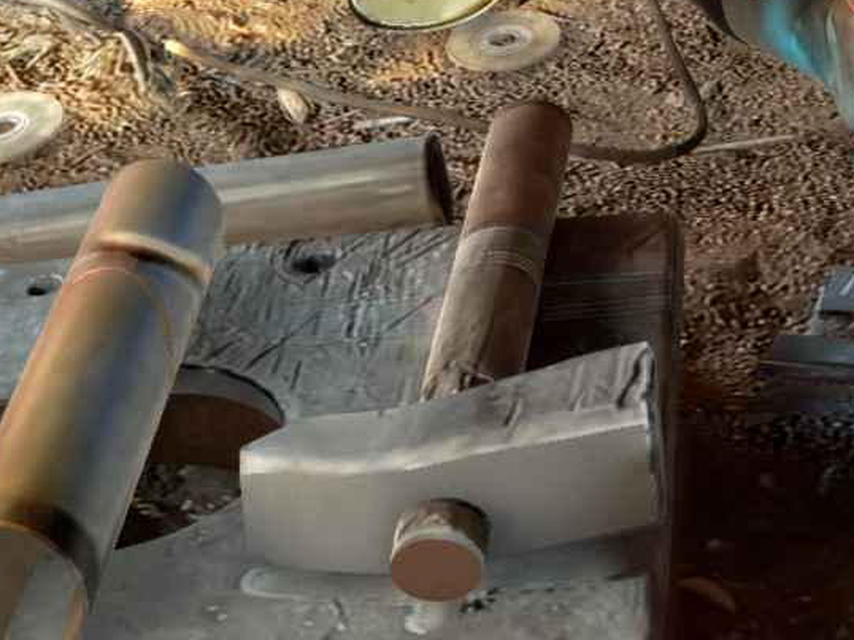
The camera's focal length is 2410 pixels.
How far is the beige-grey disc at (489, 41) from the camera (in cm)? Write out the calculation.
Actual span: about 5.9 cm
Edges: (446, 47), (559, 34)
Span in pixels = sqrt((559 - 446)^2 + (47 - 34)^2) = 114 px
Distance = focal length * actual span / span in pixels = 2410 * 5.9 / 114 = 124.7 cm
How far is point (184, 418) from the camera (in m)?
0.884
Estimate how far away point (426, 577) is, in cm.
69.5
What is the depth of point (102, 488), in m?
0.734
